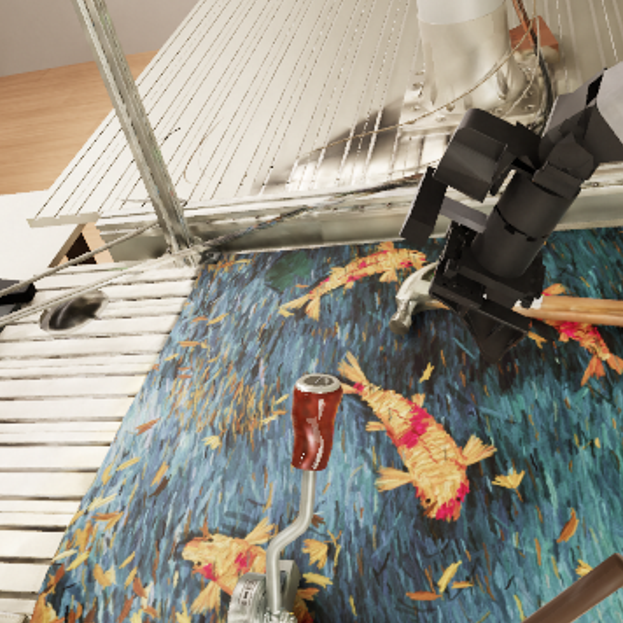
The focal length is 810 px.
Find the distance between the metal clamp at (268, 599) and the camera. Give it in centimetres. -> 69.4 cm
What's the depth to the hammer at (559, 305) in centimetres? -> 95.4 cm
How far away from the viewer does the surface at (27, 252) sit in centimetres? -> 144.5 cm
